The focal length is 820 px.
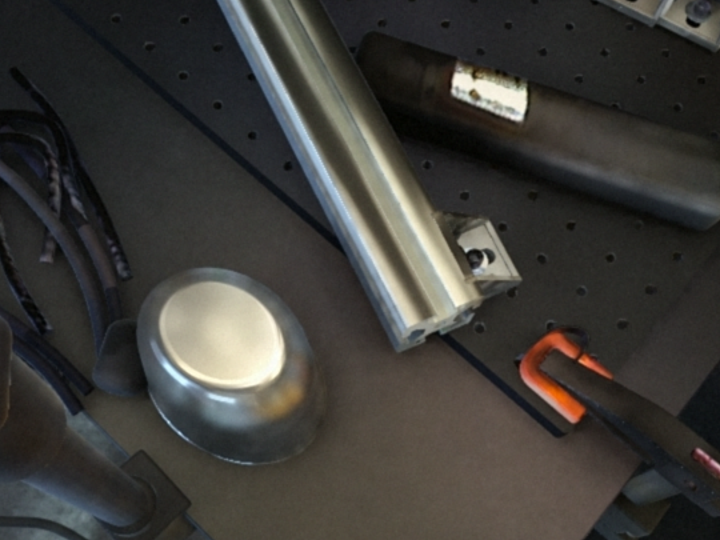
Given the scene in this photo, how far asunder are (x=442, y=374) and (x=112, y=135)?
0.210m

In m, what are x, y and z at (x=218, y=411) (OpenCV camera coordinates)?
(-0.057, 0.057, 0.331)

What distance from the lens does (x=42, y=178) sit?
0.416m

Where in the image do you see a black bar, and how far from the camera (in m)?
(543,144), 0.406 m

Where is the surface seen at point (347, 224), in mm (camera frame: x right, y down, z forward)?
(-6, -21, 379)

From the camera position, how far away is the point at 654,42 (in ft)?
1.550

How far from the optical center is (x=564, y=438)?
0.392 m

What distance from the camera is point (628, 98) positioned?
1.496 feet

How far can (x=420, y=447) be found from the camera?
0.385m

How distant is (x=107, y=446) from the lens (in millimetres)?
1122

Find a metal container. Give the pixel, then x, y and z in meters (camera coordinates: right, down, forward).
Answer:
(248,382), at (-0.044, 0.045, 0.328)

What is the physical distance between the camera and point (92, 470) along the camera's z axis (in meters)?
0.248

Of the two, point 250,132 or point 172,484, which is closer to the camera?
point 172,484

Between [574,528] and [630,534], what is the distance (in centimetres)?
8.3

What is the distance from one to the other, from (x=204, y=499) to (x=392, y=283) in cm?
12.8

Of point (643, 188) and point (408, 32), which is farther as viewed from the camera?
point (408, 32)

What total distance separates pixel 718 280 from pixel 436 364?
160mm

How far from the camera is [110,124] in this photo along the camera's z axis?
1.433ft

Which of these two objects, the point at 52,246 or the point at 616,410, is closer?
the point at 616,410
